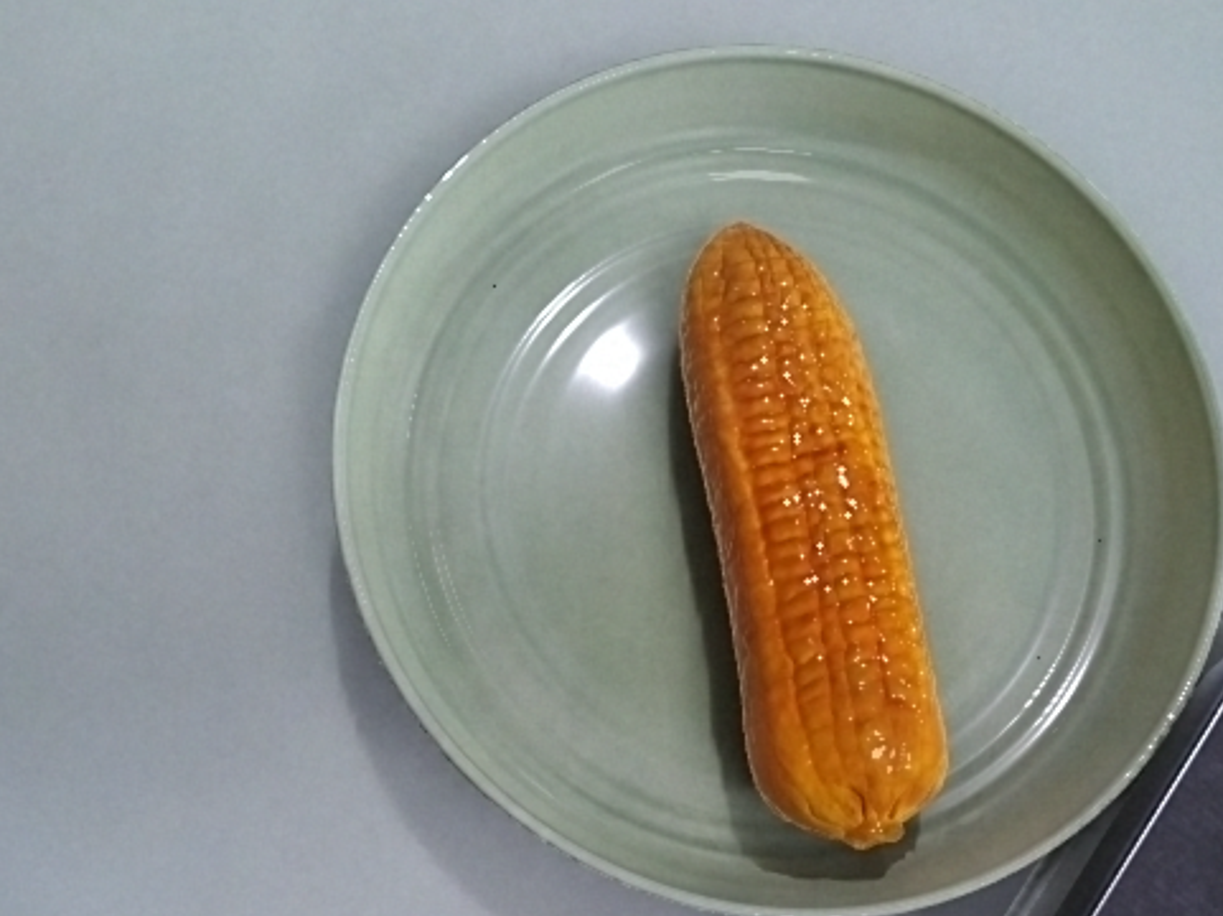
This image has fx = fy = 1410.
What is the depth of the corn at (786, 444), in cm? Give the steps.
Physical size ≈ 13.4 cm
Edge pixels: (742, 221), (867, 847)
Size in pixels = √((867 - 742)² + (847 - 221)²) = 638 px
Depth = focal length · physical size / size in pixels = 1410 · 13.4 / 638 = 29.6 cm
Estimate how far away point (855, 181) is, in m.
0.34
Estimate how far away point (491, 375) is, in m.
0.32
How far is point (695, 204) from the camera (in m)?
0.33
